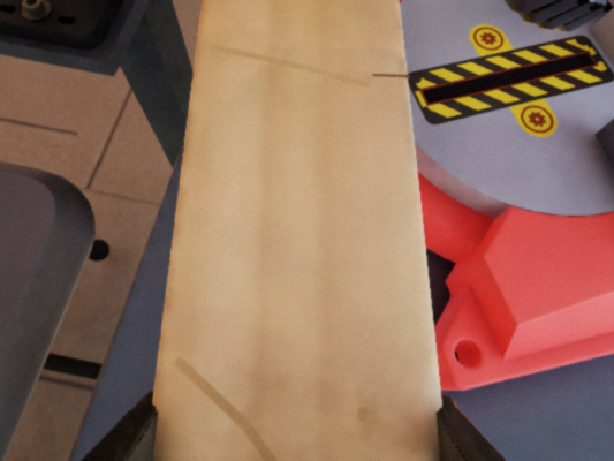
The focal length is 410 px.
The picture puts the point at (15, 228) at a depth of 482 mm.
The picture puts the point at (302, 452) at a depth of 84 mm.
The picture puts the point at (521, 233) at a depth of 166 mm.
